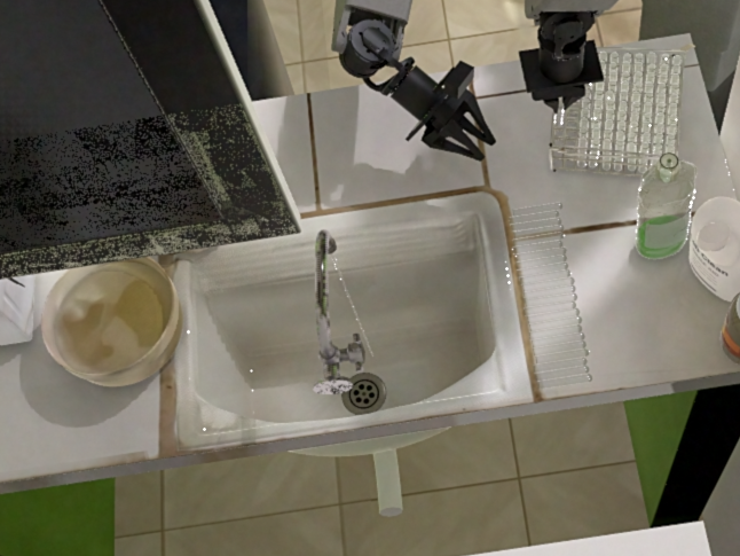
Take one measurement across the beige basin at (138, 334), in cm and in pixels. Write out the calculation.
Real size ≈ 19.0 cm
Edges: (42, 335), (183, 314)
Apparent size = √((183 − 42)² + (335 − 314)²) = 143 px
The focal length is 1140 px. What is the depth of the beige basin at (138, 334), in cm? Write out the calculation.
Distance from the camera = focal length × real size / apparent size = 1140 × 19.0 / 143 = 151.5 cm
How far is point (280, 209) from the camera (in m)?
1.010
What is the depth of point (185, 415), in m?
1.547
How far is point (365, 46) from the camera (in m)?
1.532
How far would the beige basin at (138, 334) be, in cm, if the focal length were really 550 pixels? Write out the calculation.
Distance from the camera = focal length × real size / apparent size = 550 × 19.0 / 143 = 73.1 cm
